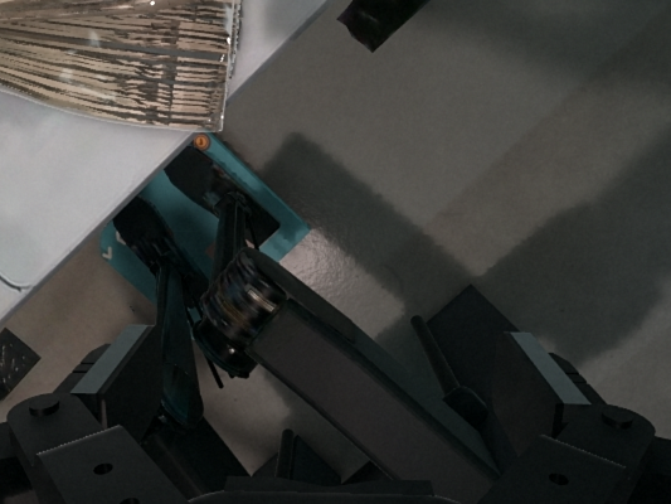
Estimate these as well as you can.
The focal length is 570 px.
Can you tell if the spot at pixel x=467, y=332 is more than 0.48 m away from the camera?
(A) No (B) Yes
(B) Yes
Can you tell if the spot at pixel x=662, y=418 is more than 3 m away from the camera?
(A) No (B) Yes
(A) No
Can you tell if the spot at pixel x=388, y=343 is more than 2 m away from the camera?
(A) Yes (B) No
(B) No
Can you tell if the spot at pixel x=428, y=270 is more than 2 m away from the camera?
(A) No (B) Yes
(A) No
